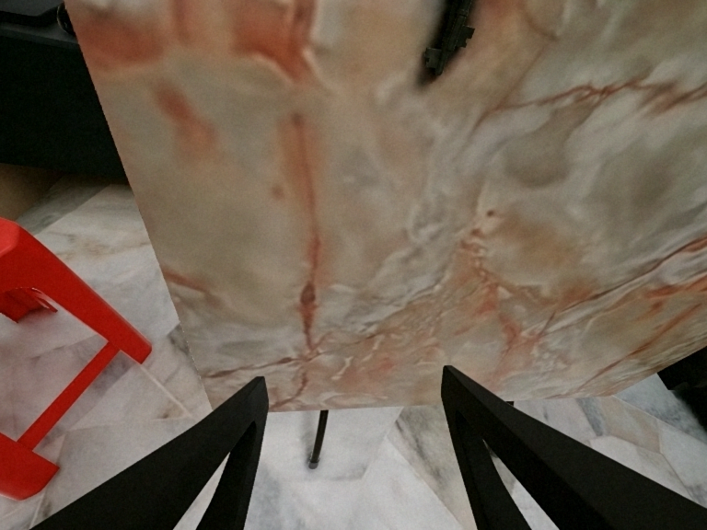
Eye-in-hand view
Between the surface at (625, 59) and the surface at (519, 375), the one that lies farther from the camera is the surface at (519, 375).
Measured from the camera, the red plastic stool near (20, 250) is 46.0 cm away.
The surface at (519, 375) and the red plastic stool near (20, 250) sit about 86.6 cm from each other.
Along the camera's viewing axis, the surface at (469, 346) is 45.9 cm out.
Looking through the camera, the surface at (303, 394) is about 51.1 cm away.
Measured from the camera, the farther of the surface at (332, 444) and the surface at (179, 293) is the surface at (332, 444).
